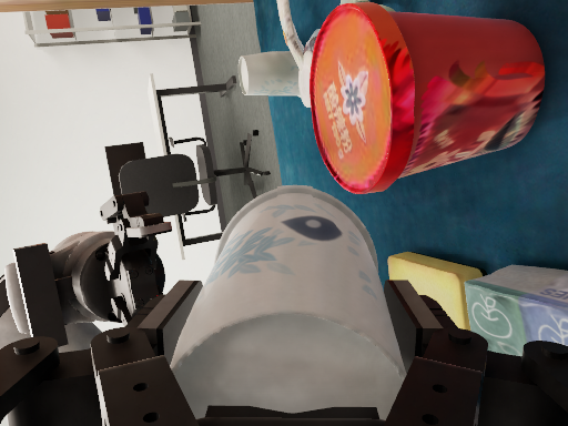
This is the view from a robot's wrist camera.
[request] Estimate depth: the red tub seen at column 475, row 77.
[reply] About 26.7 centimetres.
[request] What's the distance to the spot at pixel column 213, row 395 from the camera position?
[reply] It's about 9.9 centimetres away.
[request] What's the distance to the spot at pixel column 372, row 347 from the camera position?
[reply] About 9.6 centimetres.
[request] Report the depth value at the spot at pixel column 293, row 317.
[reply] It's roughly 9.5 centimetres from the lens.
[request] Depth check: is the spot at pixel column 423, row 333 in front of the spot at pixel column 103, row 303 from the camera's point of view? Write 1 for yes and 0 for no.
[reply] 1
